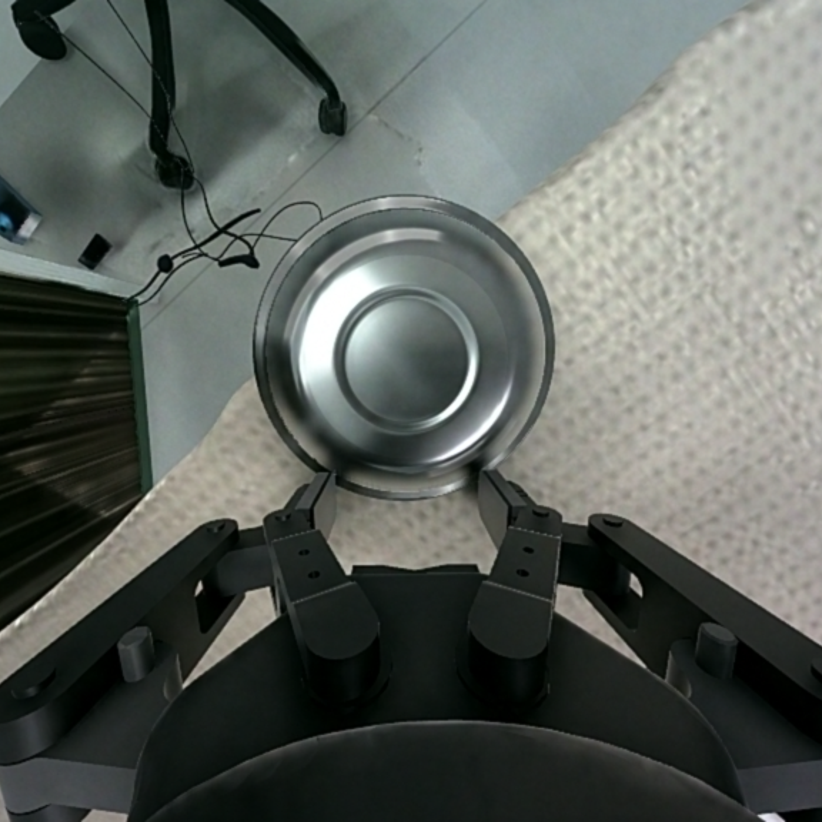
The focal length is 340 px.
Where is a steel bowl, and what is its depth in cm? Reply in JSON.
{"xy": [460, 356], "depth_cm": 10.1}
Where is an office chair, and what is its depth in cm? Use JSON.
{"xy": [328, 114], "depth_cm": 73.7}
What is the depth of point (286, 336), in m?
0.103
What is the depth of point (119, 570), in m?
0.166
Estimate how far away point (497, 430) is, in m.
0.106
